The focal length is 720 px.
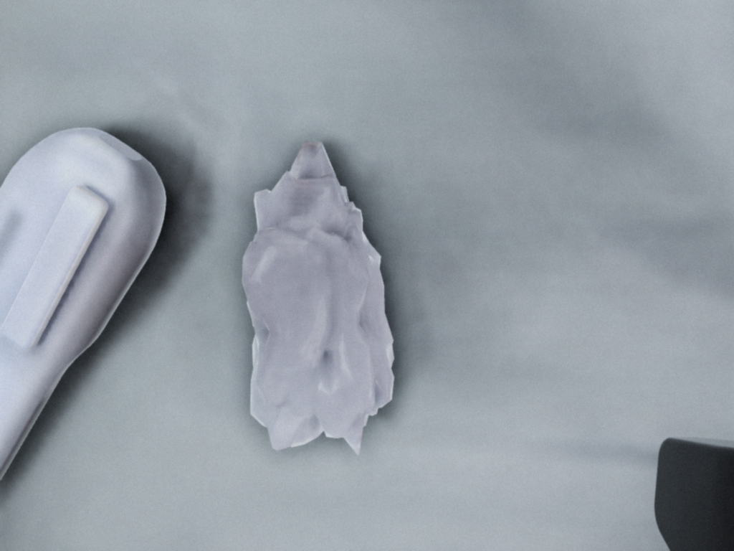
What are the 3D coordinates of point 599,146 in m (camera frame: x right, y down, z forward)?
(0.038, -0.021, 0.116)

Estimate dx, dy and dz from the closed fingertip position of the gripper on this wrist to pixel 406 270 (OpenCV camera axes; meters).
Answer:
(0.013, -0.023, 0.042)

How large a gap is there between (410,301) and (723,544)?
68 mm

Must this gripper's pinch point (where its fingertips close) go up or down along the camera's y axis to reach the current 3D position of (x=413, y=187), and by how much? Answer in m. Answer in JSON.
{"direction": "up", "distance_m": 0.037}

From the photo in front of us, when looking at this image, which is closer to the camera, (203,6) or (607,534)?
(203,6)

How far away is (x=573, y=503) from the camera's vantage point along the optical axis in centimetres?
13.7

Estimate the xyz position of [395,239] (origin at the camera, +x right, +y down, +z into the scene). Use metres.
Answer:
(0.005, -0.006, 0.124)

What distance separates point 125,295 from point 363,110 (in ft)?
0.179

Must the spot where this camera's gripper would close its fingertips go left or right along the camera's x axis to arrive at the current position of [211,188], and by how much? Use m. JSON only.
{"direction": "left", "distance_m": 0.020}

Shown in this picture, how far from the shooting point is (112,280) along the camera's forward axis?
0.380 ft

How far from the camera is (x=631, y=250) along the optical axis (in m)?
0.122

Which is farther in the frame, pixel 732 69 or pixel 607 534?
pixel 607 534

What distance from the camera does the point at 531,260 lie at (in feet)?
0.406

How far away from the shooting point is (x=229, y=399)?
13.5 centimetres

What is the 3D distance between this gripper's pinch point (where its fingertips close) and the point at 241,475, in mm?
62

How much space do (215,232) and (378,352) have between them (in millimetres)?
36

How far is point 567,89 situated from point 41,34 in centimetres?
8.5

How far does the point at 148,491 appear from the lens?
0.142m

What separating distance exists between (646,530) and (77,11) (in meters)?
0.137

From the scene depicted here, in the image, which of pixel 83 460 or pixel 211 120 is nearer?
pixel 211 120

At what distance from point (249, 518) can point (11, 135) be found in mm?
84

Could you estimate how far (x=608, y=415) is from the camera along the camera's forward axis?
0.432ft

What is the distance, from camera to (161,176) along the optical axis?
12.4 cm

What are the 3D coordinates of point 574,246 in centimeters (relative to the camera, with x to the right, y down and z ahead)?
(3.5, -0.5, 12.2)

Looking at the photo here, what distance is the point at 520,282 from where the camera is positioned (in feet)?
0.411
